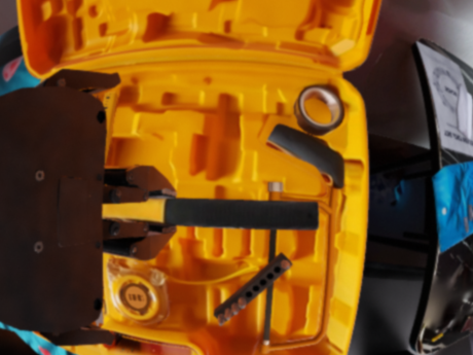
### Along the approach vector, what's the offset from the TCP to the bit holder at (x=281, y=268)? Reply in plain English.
It's 2.8 cm.

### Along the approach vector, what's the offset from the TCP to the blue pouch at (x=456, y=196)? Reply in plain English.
It's 10.0 cm.

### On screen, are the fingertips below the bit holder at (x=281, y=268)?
No.

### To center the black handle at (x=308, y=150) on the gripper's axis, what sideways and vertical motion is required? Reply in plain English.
To center the black handle at (x=308, y=150) on the tool axis, the gripper moves 11.6 cm to the right and 5.4 cm up.

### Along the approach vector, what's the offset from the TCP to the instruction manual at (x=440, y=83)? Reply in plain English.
It's 10.7 cm.

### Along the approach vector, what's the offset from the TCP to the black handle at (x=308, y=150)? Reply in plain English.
It's 4.3 cm.

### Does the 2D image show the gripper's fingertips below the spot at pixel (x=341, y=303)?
No.

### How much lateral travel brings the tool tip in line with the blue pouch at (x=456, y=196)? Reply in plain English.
Roughly 33.1 cm to the right for the blue pouch at (x=456, y=196).

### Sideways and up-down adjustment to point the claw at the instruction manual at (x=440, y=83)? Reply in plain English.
Shift 34.5 cm to the right and 18.7 cm up.

